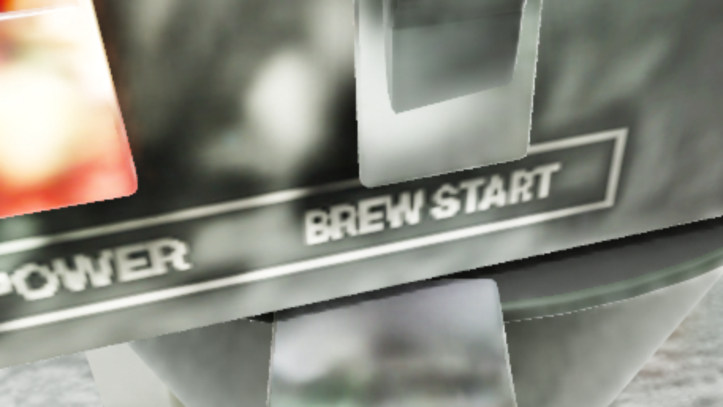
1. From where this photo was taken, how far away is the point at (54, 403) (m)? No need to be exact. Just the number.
0.52
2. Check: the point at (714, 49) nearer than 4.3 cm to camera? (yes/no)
no
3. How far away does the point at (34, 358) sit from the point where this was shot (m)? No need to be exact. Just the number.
0.10
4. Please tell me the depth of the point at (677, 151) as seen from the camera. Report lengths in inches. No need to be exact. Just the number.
4
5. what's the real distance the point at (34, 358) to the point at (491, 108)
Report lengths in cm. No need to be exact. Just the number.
5
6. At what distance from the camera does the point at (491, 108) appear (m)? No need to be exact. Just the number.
0.09
